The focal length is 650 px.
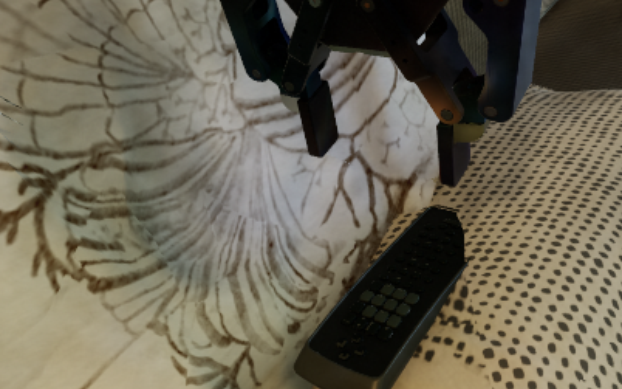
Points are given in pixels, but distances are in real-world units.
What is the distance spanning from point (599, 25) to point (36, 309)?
800 millimetres

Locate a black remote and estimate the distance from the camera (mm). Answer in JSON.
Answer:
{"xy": [381, 320], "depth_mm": 355}

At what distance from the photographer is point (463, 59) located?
28.1 centimetres

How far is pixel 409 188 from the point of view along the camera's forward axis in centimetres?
45.1

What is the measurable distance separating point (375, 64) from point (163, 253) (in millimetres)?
192

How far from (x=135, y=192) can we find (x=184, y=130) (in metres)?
0.049

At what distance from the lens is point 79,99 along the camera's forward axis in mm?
302

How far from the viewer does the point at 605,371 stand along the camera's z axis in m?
0.326

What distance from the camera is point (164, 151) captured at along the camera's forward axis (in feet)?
1.142

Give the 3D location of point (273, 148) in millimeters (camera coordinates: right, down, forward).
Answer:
(-23, -28, 396)

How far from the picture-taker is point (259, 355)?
1.206 feet

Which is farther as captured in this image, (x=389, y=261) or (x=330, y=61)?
(x=330, y=61)

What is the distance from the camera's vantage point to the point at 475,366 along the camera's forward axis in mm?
329

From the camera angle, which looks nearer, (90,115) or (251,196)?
(90,115)

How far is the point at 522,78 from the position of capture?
256 mm

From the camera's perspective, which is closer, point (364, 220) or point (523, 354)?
point (523, 354)

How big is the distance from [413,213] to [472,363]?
0.444 ft

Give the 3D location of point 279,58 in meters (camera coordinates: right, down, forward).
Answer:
(-0.016, -0.068, 0.325)
